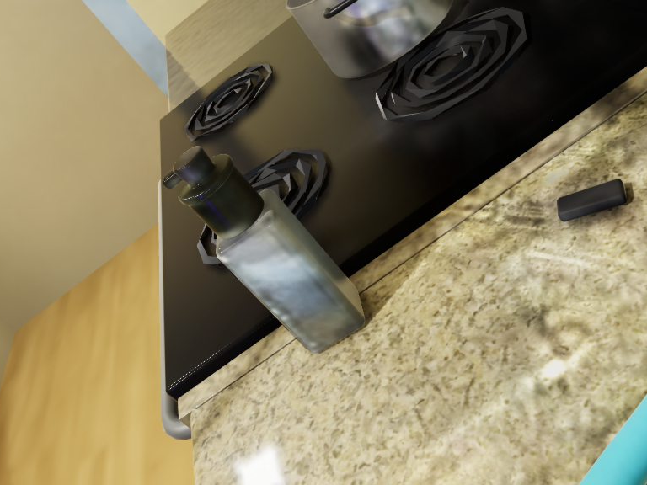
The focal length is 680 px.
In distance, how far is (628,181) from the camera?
476mm

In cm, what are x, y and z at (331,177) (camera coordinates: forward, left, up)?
(70.6, -0.8, 6.8)

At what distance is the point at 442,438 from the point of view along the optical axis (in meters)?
0.417

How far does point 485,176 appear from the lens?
572 millimetres

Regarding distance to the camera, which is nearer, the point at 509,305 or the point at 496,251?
the point at 509,305

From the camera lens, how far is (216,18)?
1.627 meters

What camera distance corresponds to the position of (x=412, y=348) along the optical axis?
485 mm

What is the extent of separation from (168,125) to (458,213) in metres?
0.757

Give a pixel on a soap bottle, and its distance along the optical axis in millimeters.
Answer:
(270, 253), 481 millimeters

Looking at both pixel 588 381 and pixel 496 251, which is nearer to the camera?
pixel 588 381

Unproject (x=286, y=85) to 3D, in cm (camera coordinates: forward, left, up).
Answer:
(98.0, 5.4, 22.7)

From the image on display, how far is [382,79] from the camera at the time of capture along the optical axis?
800mm

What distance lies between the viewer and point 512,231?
1.667 feet

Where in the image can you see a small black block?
(594,201)

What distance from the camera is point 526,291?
46.0 cm

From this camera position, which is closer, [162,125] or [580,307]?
[580,307]

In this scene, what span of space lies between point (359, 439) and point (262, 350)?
15.8cm

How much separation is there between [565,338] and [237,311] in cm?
31.3

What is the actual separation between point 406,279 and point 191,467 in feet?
5.115
